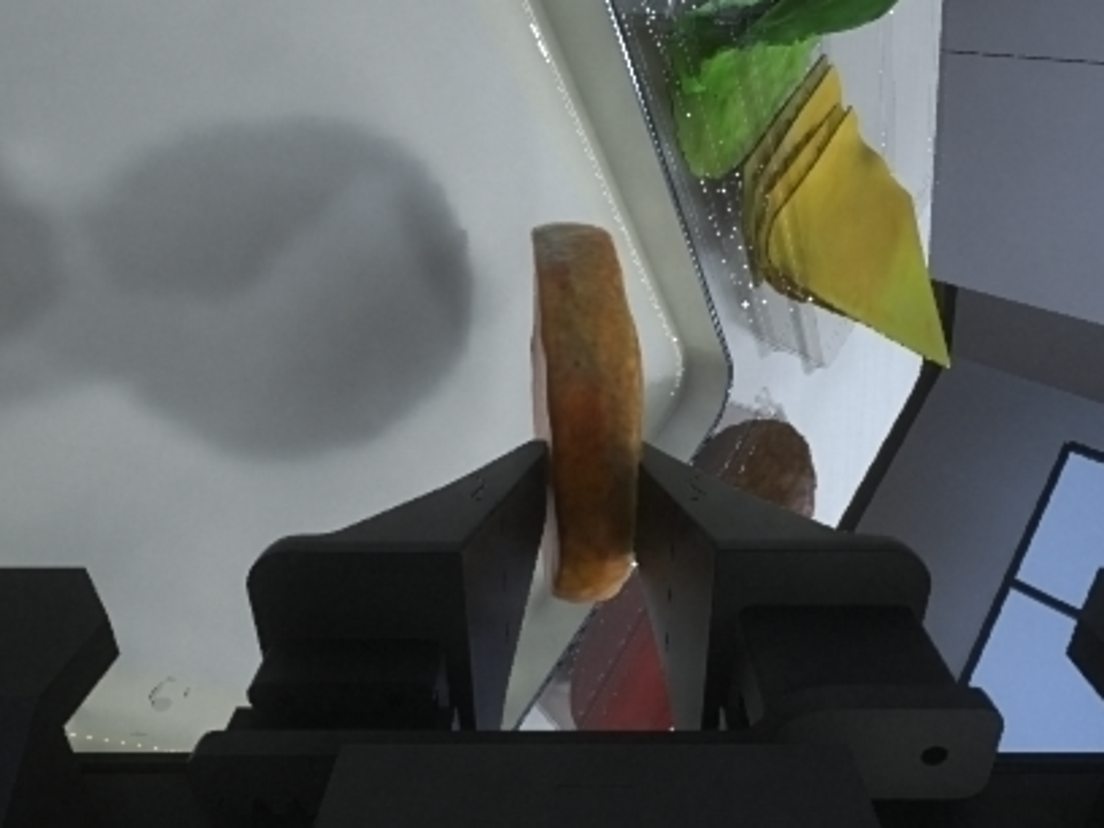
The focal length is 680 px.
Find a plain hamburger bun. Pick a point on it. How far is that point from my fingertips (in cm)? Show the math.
Where the fingertips would meet: pixel (587, 454), depth ≈ 16.3 cm
Plain hamburger bun: pixel (585, 504), depth ≈ 13.5 cm
Forward = object depth - fingertip depth = 13.5 - 16.3 = -2.8 cm
Right of the fingertips ≈ 0.0 cm
Down from the fingertips ≈ 0.5 cm
Straight-line distance = √(forward² + right² + down²) = √((-2.8)² + 0.0² + 0.5²) = 2.8 cm
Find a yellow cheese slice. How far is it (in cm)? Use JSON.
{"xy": [869, 217], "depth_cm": 34.0}
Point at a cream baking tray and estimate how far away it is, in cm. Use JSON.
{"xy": [561, 55], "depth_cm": 22.8}
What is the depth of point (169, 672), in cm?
19.6
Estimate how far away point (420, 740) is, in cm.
7.7
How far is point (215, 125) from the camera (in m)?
0.159
